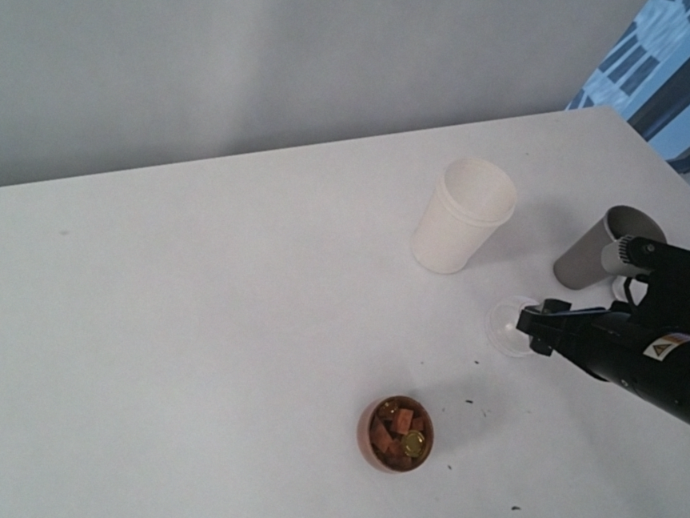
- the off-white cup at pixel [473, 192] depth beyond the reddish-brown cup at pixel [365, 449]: 151 millimeters
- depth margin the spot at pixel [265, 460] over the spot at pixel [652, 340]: 134 millimeters
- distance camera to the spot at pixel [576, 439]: 365 millimeters
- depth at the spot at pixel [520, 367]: 408 millimeters
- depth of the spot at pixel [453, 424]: 366 millimeters
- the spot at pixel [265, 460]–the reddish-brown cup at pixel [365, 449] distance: 119 millimeters
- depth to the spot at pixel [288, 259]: 465 millimeters
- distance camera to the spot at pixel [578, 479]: 343 millimeters
